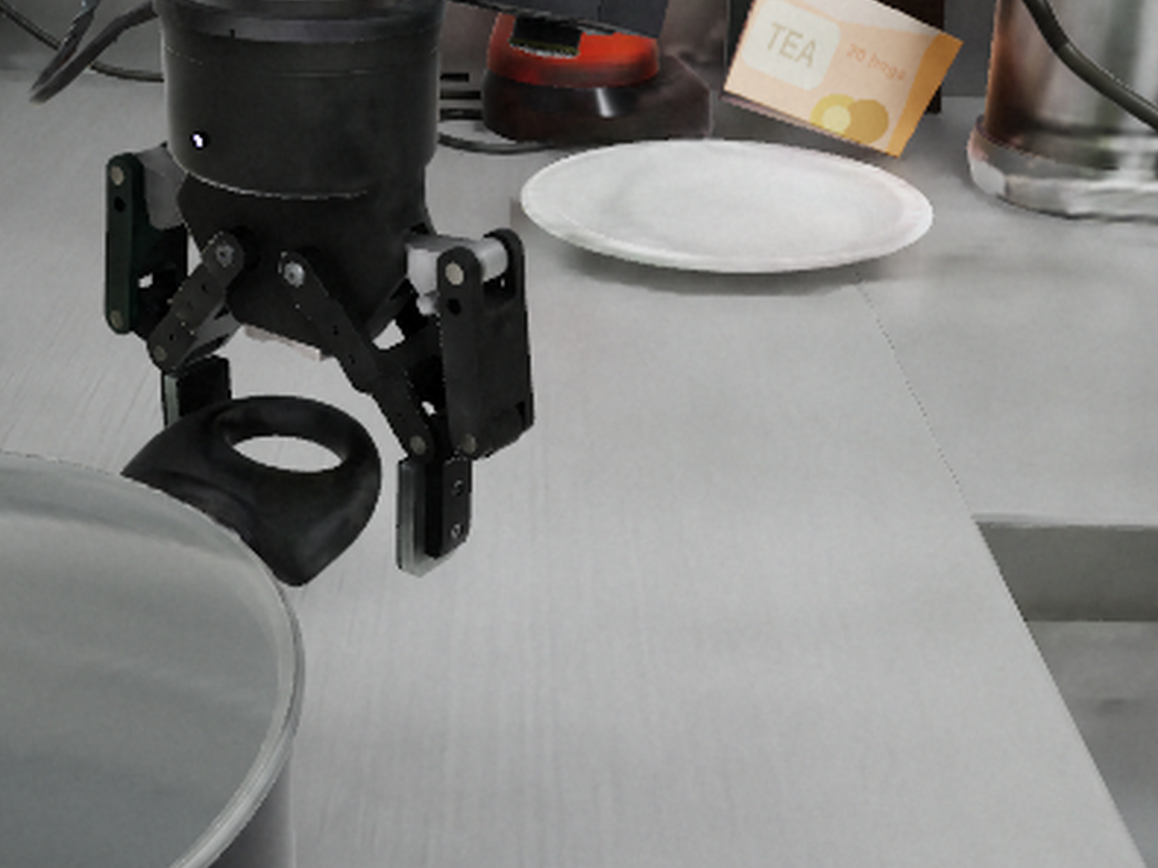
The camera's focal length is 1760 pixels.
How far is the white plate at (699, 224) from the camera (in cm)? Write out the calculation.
Actual span ≈ 23.5 cm
Opposite edges: (522, 206), (932, 206)
Apparent span = 932 - 522 = 410 px
Depth = focal length · actual span / apparent span = 1760 · 23.5 / 410 = 100.9 cm
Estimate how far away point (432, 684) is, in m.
0.598
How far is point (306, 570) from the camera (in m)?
0.488
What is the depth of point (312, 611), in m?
0.637
